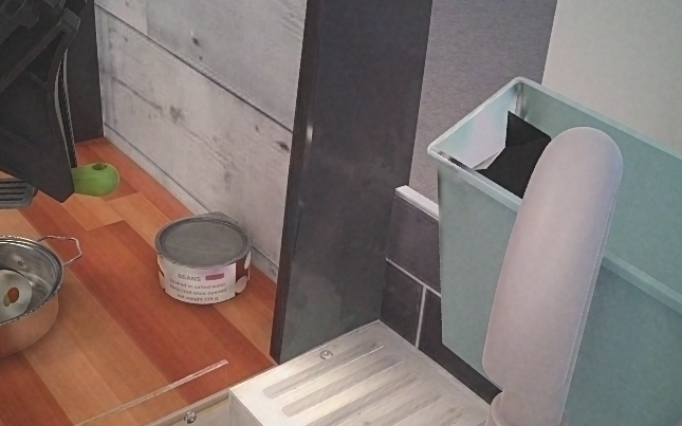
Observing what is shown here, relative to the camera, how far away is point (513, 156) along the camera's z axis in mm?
433

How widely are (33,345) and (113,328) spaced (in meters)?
0.048

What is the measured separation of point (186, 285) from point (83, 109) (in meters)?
0.253

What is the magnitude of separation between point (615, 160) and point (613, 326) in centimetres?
10.6

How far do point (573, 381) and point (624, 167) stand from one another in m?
0.099

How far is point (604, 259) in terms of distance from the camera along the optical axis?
0.356 meters

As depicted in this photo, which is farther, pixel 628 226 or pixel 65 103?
pixel 65 103

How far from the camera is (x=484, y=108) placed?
1.420ft

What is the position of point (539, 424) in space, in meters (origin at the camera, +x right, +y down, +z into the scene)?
(0.084, 0.089, 0.380)

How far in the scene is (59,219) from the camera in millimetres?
664

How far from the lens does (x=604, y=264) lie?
0.357 metres

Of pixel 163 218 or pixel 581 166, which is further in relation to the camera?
pixel 163 218

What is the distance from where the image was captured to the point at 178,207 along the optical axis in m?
0.689

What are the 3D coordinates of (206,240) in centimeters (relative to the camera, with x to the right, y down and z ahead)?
(-9.0, 1.8, 60.0)

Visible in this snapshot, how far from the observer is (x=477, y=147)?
440mm

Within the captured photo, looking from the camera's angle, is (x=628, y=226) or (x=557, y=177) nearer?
(x=557, y=177)

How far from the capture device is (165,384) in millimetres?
521
